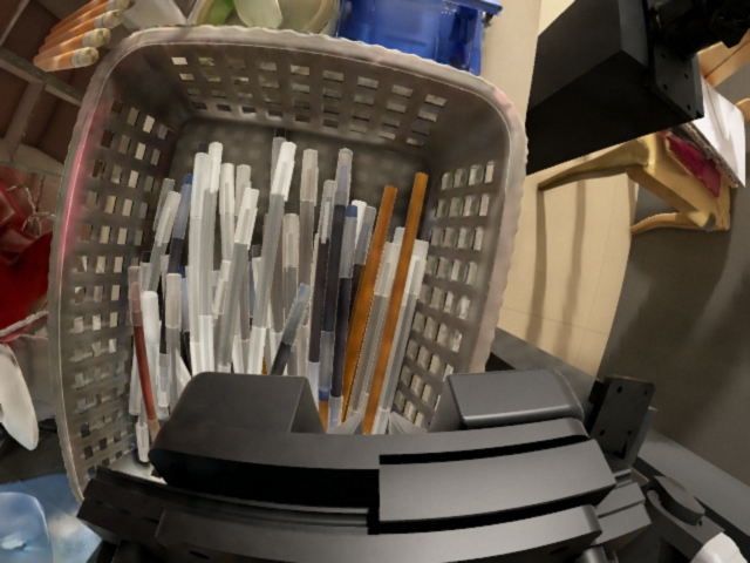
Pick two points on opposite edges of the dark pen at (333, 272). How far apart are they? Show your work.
True size ≈ 14.1 cm
Edges: (321, 401), (345, 149)
Size in pixels = √((345 − 321)² + (401 − 149)²) = 253 px
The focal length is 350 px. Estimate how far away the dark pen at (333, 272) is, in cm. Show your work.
Depth = focal length × true size / size in pixels = 350 × 14.1 / 253 = 19.5 cm
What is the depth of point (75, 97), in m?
0.129
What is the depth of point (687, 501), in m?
0.134
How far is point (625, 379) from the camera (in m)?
0.233
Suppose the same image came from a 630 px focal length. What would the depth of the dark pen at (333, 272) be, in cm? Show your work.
Depth = focal length × true size / size in pixels = 630 × 14.1 / 253 = 35.1 cm
